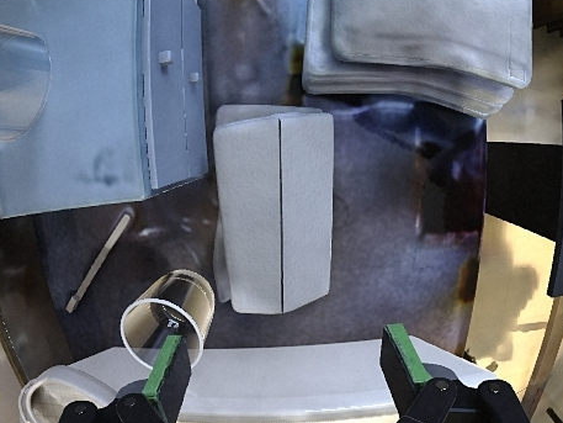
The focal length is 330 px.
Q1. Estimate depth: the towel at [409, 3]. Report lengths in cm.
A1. 19.5

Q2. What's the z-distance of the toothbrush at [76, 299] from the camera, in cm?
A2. 32.3

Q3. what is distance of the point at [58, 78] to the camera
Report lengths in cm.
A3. 15.7

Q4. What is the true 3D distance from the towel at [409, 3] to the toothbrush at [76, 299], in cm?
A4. 42.8

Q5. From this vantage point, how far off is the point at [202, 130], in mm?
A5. 280

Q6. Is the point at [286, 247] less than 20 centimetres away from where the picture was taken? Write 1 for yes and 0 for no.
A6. 0

